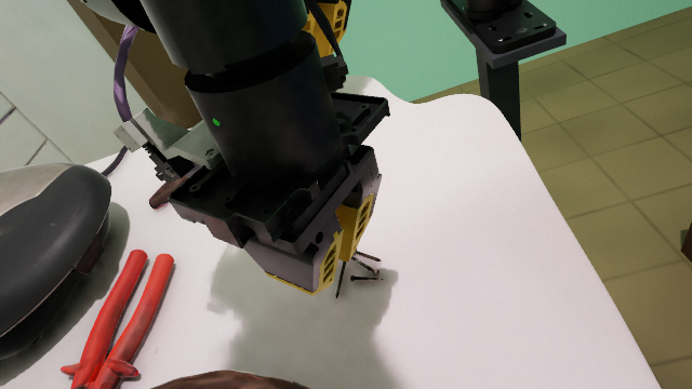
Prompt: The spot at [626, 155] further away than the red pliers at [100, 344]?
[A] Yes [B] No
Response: A

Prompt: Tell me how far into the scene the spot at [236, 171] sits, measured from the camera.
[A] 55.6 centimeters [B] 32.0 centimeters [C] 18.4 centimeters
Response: C

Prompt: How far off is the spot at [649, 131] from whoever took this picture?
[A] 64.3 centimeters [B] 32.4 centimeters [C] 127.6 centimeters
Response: C

